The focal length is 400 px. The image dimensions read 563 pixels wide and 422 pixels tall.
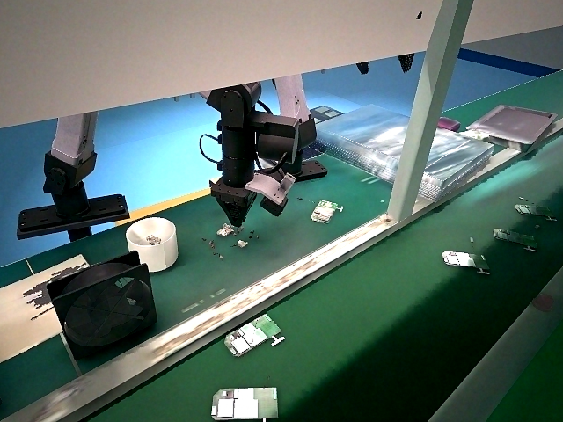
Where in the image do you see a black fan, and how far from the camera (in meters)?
(86, 303), 0.553 meters

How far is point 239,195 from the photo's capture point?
26.52 inches

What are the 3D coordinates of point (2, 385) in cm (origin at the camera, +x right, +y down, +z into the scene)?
(-37.1, 23.2, 52.5)

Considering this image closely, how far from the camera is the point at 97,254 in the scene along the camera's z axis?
2.456 feet

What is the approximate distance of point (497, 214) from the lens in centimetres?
98.0

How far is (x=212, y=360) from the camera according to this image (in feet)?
1.962

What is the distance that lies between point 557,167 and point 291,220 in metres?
0.915

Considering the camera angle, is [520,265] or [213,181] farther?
[213,181]

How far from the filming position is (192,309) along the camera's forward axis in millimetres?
650

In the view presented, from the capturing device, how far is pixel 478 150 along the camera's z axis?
3.716 feet

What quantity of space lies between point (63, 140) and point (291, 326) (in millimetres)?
521

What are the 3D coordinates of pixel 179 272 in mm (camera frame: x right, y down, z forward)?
(-185, 112, 721)

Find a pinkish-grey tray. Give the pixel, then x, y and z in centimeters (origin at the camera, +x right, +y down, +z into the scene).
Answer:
(527, 121), at (89.0, -32.3, 143.1)

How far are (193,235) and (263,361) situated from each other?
317 millimetres

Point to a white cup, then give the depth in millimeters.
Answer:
(158, 228), 751 millimeters

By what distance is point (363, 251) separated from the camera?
2.731ft

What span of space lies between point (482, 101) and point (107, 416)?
173.6cm

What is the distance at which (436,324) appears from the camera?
67.9cm

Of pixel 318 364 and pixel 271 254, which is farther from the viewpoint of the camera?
pixel 271 254

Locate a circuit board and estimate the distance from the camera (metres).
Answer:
(237, 345), 0.617 metres

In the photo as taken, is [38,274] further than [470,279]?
No
